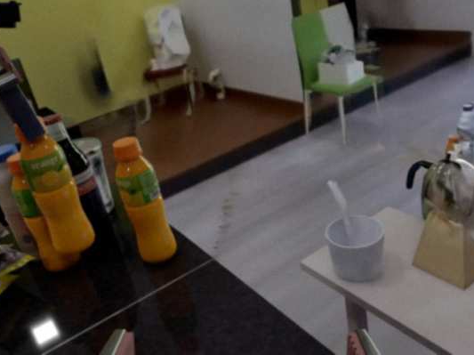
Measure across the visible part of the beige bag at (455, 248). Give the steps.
Physical size ~ 13.0 cm
Edges: (441, 279), (466, 228)
Size in pixels = sqrt((466 - 441)**2 + (279 - 228)**2) = 57 px
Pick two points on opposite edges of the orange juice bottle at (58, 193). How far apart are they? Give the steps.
Physical size ~ 4.6 cm
Edges: (36, 202), (76, 187)
Size in pixels = sqrt((76 - 36)**2 + (202 - 187)**2) = 43 px
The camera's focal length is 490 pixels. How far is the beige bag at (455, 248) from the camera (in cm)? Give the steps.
Depth = focal length * physical size / size in pixels = 490 * 13.0 / 57 = 111.8 cm
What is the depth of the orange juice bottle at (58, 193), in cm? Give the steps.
Depth = focal length * physical size / size in pixels = 490 * 4.6 / 43 = 52.4 cm
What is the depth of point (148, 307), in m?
0.553
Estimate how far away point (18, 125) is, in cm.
49.8
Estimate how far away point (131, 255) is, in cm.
65.6
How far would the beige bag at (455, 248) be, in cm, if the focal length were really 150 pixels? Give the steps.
Depth = focal length * physical size / size in pixels = 150 * 13.0 / 57 = 34.2 cm
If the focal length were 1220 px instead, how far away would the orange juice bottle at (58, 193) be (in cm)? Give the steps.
Depth = focal length * physical size / size in pixels = 1220 * 4.6 / 43 = 130.5 cm
